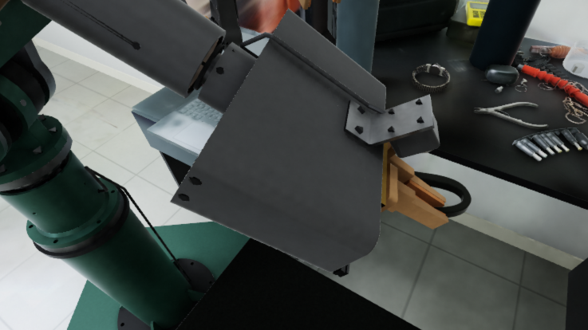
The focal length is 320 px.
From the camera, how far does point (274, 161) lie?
135 mm

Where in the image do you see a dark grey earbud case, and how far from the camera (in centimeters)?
(499,72), 57.7 centimeters

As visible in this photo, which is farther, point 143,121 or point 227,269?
point 143,121

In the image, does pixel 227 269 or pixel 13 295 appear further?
pixel 13 295

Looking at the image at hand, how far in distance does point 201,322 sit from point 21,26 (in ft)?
1.916

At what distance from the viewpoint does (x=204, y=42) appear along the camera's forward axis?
0.514 feet

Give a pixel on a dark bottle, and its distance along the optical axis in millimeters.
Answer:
(503,33), 559 millimeters

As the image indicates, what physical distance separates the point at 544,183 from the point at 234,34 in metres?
0.548

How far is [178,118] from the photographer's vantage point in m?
0.951

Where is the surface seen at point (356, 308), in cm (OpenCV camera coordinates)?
(13.4, 30.2, 68.2)

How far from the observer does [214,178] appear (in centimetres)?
12.7

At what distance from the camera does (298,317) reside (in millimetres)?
681

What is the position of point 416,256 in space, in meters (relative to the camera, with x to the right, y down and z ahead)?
(0.462, 0.340, 1.177)

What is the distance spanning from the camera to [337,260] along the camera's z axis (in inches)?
6.16

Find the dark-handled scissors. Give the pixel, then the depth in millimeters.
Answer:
(436,180), 236 millimeters

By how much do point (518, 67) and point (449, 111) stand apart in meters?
0.215

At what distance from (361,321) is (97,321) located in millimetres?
689

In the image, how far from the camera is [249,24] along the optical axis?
0.799m

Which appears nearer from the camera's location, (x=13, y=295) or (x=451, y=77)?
(x=451, y=77)

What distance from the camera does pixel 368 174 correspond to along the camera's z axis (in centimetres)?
16.5
